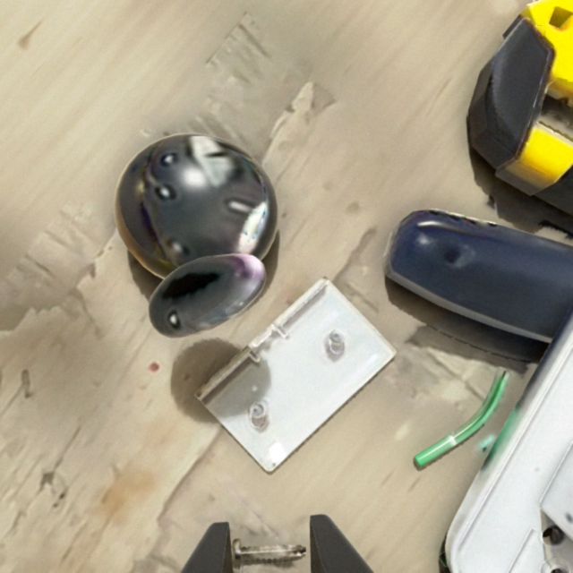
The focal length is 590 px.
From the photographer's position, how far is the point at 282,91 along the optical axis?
6.03 inches

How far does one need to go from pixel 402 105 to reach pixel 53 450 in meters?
0.12

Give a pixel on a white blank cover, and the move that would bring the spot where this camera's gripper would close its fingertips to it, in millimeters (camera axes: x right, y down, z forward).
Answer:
[274,406], offset (0, -17, 40)

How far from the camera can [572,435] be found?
13.7 centimetres

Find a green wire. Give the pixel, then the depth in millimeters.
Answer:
[500,381], 145 millimeters

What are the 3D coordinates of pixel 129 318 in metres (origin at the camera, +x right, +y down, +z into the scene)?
(-0.039, 0.008, 0.147)

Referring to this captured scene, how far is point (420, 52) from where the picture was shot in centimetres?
15.5

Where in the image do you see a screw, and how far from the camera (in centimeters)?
[250,553], 13.8 centimeters

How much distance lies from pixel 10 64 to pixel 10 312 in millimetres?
63

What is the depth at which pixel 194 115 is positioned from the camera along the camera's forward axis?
5.97 inches

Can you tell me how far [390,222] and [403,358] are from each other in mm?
35

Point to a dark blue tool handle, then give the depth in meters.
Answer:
(491, 284), 0.136 meters

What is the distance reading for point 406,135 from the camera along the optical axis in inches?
6.04

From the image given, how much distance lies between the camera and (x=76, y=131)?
15.0 cm

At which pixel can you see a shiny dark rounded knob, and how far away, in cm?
(172,189), 12.6 cm

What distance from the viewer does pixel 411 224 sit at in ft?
0.45

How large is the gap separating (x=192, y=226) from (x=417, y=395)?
0.07 metres

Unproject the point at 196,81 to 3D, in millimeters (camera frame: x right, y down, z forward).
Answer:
(-23, -53, 153)

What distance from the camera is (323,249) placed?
150 mm
